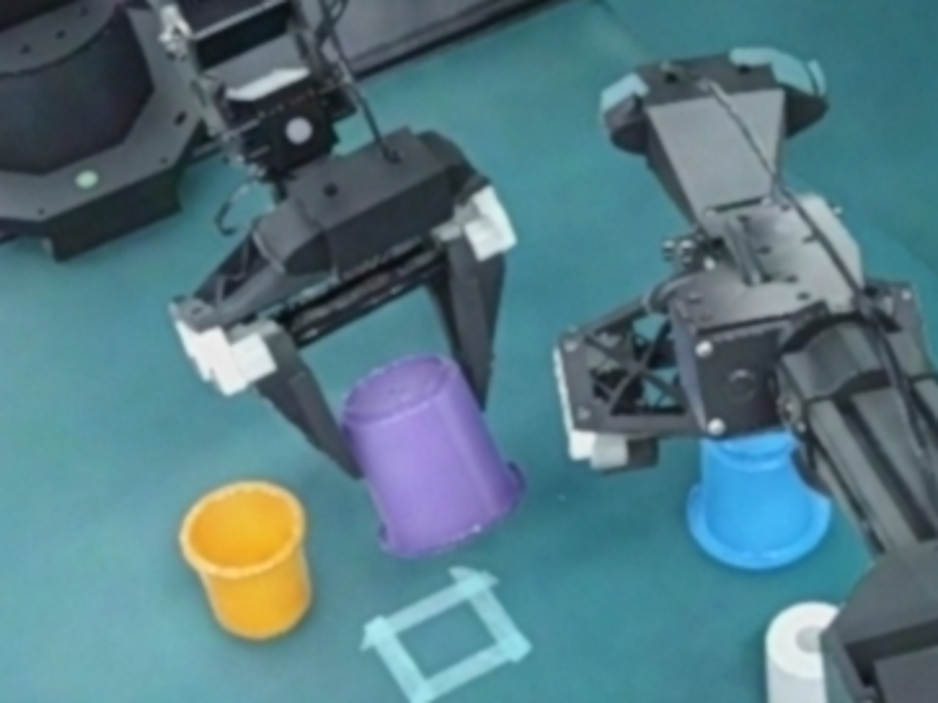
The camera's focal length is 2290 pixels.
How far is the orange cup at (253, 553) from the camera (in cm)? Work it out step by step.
Physical span: about 7.7 cm
Edges: (221, 488), (289, 625)
Apparent span = sqrt((289 - 221)^2 + (625 - 488)^2) = 153 px
Distance from the camera = focal length * physical span / apparent span = 2290 * 7.7 / 153 = 115.2 cm
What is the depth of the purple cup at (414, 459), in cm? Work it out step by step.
Physical span: about 6.1 cm
Edges: (366, 483), (486, 424)
Apparent span = sqrt((486 - 366)^2 + (483 - 424)^2) = 134 px
Distance from the camera = focal length * physical span / apparent span = 2290 * 6.1 / 134 = 104.2 cm
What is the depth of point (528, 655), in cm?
115.3
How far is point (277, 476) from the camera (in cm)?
124.6
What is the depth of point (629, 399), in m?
0.94
